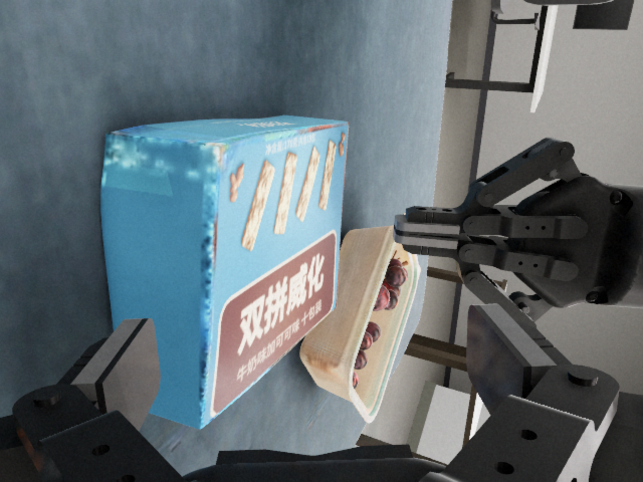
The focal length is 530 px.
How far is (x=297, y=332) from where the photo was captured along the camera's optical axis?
13.07 inches

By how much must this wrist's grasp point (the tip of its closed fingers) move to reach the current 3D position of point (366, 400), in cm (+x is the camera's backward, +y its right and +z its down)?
(-37.0, 4.6, 12.9)

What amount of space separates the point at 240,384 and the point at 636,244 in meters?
0.229

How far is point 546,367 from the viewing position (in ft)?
0.358

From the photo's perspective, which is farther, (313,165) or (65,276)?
(313,165)

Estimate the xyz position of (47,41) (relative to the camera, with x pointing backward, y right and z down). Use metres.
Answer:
(-0.193, -0.101, -0.074)

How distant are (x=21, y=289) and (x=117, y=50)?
0.349 feet

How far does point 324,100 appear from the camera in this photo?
1.410 feet

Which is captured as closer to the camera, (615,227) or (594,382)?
(594,382)

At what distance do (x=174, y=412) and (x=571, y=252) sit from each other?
0.805ft

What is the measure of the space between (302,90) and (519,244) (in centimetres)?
18.6

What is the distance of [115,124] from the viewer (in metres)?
0.230

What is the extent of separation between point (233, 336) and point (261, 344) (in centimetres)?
3.5

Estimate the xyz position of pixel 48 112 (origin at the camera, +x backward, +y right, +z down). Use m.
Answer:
(-0.198, -0.104, -0.049)

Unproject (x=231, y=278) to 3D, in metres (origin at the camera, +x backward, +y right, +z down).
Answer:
(-0.242, -0.041, 0.017)

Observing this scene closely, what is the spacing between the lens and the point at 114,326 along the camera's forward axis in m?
0.250

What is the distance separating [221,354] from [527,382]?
0.166 metres

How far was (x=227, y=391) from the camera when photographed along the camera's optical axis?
0.263 meters

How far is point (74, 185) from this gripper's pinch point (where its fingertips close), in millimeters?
127

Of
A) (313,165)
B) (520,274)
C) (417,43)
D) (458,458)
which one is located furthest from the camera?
(417,43)

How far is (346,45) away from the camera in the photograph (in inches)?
17.75

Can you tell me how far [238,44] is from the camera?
0.306m

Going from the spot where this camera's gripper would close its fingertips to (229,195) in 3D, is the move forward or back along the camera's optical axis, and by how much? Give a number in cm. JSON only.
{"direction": "forward", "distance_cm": 7.4}

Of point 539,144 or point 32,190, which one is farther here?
point 539,144

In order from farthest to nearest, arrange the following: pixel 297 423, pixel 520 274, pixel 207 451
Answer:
pixel 297 423, pixel 207 451, pixel 520 274

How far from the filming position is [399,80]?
611mm

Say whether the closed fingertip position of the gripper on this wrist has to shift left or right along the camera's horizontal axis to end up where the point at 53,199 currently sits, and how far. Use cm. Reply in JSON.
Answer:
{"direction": "left", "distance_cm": 10.3}
